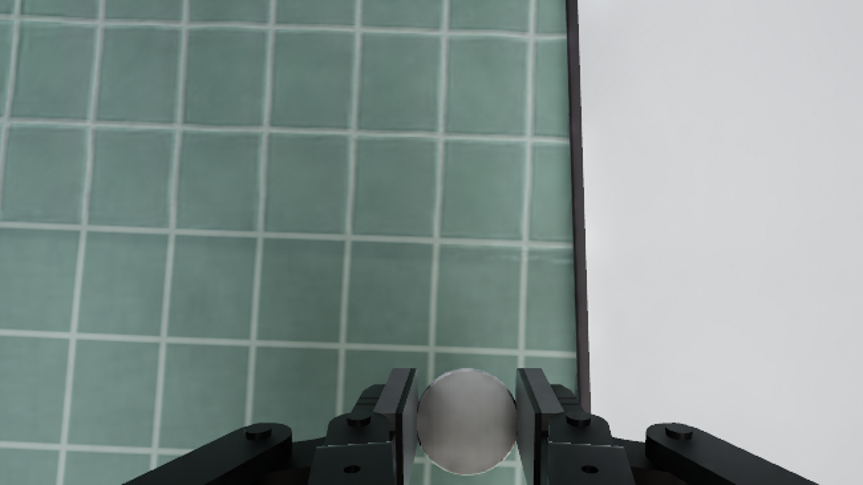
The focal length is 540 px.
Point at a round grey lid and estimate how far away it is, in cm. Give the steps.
Location: (454, 431)
Opposite edges: (467, 368), (467, 475)
Span in the image = 475 − 368 = 107 px
Physical span ≈ 3.0 cm
Distance from the camera = focal length × physical span / span in the image = 540 × 3.0 / 107 = 15.1 cm
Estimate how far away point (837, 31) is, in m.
0.237
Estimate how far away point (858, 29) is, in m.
0.237
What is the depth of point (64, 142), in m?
0.239
